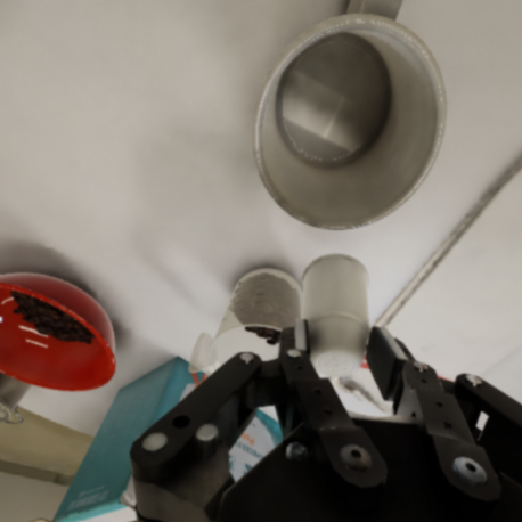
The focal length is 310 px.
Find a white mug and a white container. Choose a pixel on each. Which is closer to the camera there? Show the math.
White mug: pixel (336, 105), depth ≈ 20.0 cm
White container: pixel (332, 287), depth ≈ 17.6 cm
Comparison: 17.6 < 20.0
Answer: white container
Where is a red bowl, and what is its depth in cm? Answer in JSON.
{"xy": [34, 363], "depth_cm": 36.3}
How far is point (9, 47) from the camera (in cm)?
19.8
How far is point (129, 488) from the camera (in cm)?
28.4
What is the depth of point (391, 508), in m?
0.068
